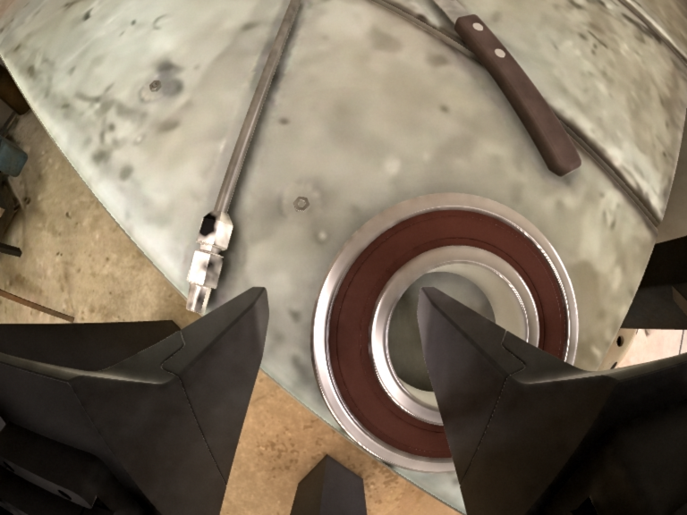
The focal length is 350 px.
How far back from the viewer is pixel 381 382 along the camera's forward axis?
0.355ft

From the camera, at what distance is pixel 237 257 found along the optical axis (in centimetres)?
14.1

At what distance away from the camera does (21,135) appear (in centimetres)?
109.1

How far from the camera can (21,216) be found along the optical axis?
103.2cm

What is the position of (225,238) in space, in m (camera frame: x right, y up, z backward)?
(-0.047, 0.008, -0.134)

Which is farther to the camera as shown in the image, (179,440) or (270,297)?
(270,297)

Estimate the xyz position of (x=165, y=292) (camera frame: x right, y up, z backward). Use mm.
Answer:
(-559, -111, -990)

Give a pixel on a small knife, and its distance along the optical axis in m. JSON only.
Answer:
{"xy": [476, 30], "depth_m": 0.146}

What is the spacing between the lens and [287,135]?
0.488 feet

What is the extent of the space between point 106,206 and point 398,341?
15.4 cm

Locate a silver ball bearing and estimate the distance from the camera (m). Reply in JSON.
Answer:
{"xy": [523, 279], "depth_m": 0.114}

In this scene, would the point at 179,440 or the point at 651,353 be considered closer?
the point at 179,440

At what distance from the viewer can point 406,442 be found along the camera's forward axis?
0.106 metres

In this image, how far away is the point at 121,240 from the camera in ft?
3.329

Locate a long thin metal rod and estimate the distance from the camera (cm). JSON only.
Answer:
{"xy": [217, 235], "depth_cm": 13.1}

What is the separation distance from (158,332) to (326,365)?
886mm

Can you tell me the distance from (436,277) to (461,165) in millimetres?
52

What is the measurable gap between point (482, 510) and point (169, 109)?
199 mm

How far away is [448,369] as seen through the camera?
0.077 metres

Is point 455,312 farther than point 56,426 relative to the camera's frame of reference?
Yes
